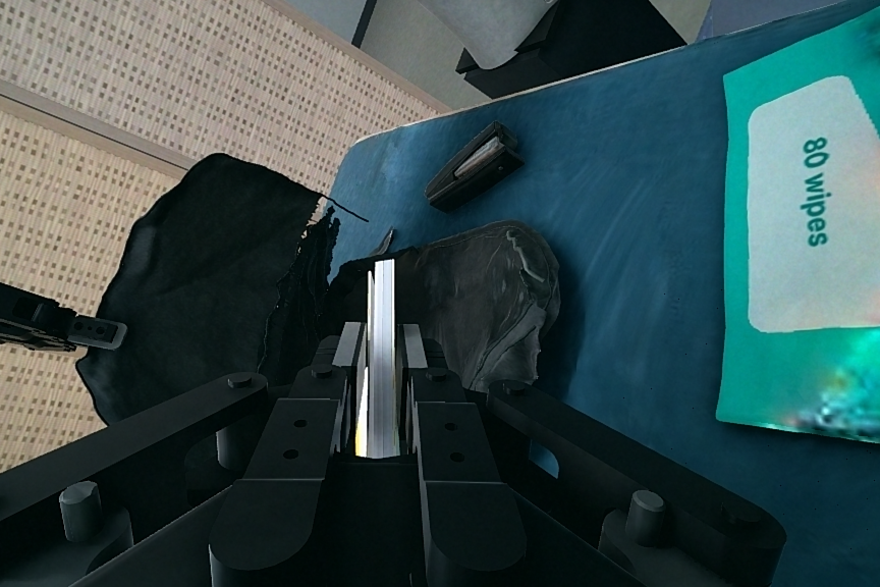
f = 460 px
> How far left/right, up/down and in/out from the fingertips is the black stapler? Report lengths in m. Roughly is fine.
0.08 metres to the right, then 0.05 metres up, then 0.38 metres forward
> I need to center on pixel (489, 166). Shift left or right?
right
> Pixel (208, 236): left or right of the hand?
left
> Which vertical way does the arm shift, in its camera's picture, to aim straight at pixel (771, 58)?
up
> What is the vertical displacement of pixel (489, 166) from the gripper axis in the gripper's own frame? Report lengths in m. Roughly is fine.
0.06 metres up
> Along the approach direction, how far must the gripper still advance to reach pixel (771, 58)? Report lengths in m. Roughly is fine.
0.15 metres
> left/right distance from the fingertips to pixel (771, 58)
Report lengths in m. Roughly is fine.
0.23 metres to the right
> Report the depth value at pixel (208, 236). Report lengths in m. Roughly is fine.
0.40 metres
